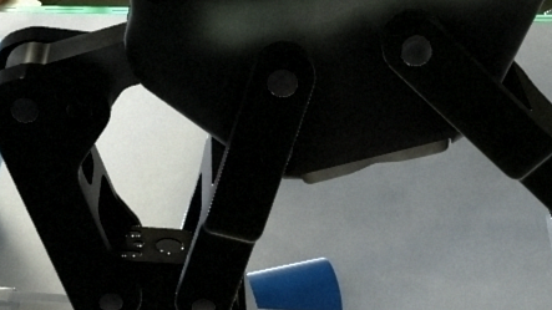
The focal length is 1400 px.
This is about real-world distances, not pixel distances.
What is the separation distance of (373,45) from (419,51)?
1.1 cm

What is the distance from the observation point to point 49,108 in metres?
0.27

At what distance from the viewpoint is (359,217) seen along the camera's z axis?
0.65 meters

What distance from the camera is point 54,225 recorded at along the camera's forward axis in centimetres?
28.3

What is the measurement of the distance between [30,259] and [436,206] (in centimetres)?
18.7

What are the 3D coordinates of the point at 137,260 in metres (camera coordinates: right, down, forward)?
(-0.029, 0.022, 0.296)

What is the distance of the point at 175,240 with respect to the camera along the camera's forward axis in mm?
305

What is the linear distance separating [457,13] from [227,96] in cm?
4.7

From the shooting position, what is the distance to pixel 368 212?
0.65 m

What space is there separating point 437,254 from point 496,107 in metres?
0.36

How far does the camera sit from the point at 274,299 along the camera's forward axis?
1.835 feet

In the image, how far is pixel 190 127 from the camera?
2.339 feet

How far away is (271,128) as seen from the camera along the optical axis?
270 millimetres

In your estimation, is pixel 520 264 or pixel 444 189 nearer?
pixel 520 264

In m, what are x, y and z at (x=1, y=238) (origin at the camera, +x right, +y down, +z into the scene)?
(-0.124, 0.038, 0.642)

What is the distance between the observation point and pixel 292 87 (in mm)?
265

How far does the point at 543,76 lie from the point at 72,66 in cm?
50.2

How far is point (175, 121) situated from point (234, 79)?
17.68 inches

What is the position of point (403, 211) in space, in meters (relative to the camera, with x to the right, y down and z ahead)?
(0.059, 0.026, 0.648)
